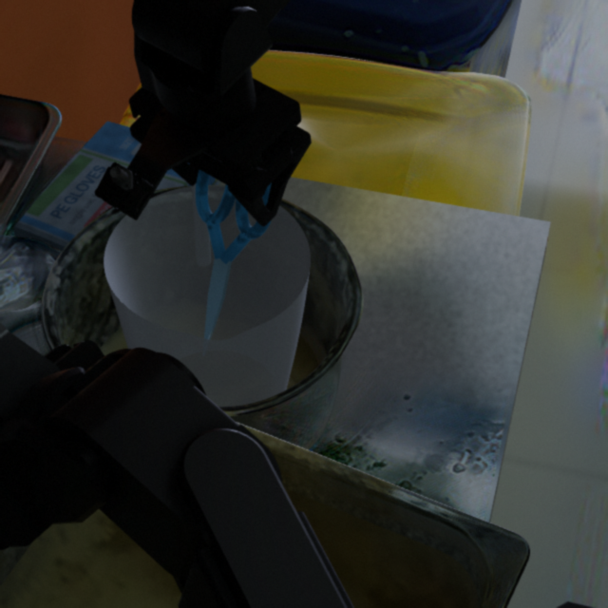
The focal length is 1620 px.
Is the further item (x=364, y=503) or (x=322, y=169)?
(x=322, y=169)

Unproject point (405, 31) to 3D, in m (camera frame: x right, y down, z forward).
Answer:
(0.121, -0.325, 1.928)

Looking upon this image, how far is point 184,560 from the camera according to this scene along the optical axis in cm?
76.2

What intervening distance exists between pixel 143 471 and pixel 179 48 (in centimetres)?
34.5

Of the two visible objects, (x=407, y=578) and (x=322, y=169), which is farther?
(x=322, y=169)

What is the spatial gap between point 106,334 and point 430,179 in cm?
52.4

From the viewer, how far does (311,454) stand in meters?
1.085

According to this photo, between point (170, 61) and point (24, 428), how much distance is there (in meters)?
0.336

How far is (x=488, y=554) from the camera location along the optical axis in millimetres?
1036

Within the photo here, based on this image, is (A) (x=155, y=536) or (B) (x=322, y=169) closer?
(A) (x=155, y=536)

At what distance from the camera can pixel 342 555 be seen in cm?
111.1

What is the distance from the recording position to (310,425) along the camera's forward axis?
1228mm

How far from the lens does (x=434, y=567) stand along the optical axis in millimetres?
1076

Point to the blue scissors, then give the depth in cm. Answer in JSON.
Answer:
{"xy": [218, 283], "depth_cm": 118.2}

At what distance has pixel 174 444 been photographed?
75.4 cm

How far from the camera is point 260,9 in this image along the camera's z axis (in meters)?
1.016

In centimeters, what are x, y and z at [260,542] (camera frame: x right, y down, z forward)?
(-1.9, 10.7, 72.3)
